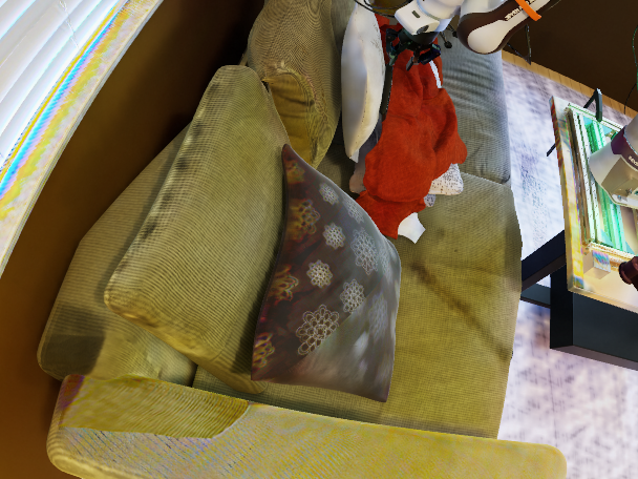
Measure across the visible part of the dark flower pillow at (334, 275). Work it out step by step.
Physical size ≈ 40.8 cm
Edge pixels: (318, 387), (347, 194)
Apparent size = √((347 − 318)² + (387 − 194)²) = 195 px
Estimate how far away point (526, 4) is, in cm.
65.2
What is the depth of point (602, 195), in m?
1.013
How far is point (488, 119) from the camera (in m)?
1.473
